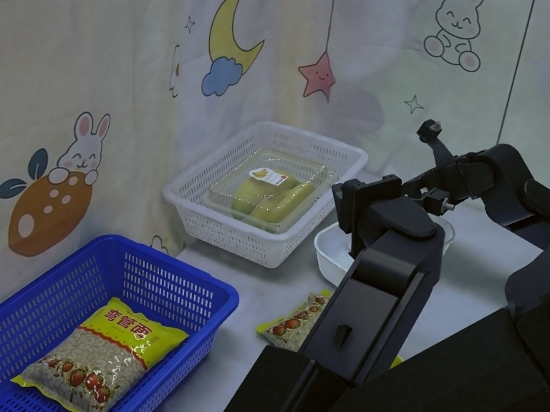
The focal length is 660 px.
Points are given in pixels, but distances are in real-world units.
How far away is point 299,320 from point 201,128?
0.428m

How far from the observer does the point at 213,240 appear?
1179 mm

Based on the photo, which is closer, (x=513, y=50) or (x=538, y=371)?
(x=538, y=371)

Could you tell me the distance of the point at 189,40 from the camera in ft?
3.589

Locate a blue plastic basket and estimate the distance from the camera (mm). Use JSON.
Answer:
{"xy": [223, 302], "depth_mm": 954}

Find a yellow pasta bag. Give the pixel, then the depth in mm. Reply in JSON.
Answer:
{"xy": [115, 330], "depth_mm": 957}

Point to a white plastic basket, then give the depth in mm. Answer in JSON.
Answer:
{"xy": [271, 248], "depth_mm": 1096}

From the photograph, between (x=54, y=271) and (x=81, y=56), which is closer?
(x=81, y=56)

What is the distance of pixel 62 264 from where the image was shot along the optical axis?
978mm

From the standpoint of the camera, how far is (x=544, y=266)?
1.683ft

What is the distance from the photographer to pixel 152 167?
3.587 ft

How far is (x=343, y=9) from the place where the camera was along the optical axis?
127.5 centimetres

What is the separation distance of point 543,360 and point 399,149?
0.925 metres

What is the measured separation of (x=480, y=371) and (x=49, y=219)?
2.044 ft

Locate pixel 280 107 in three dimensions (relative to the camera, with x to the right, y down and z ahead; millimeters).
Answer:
(12, -210, 1410)

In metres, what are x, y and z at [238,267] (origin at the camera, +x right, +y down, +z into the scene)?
(-0.065, 0.109, 1.156)

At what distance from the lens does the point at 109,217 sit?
1.032 metres

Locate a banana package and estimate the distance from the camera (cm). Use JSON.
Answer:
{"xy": [266, 174], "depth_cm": 123.7}

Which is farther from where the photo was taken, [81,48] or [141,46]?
[141,46]

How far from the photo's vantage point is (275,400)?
0.593 m

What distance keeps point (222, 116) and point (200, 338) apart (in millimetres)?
530
